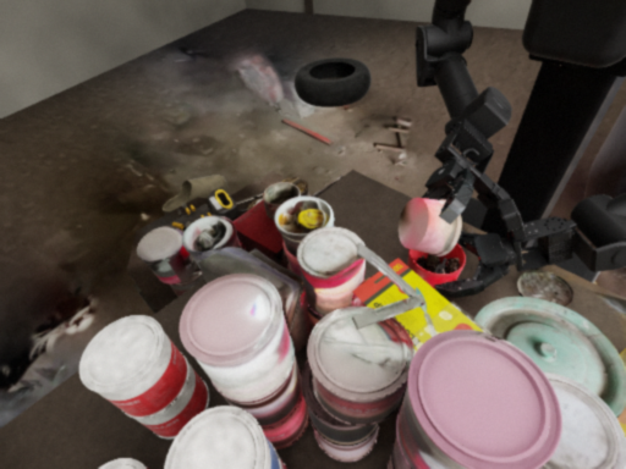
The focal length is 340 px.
Depth of the green lidded pot at (596, 338) from the viewer? Round it.
54cm
Jaw opening for the can at (240, 335)? Round it.
10cm
length the can at (240, 335) please
Round it.
15cm
Checking: how far is the paint can at (176, 417) from the can at (240, 335)? Round it.
29cm
Given the paint can at (176, 417) and the can at (240, 335), return the one farther from the camera.
the paint can
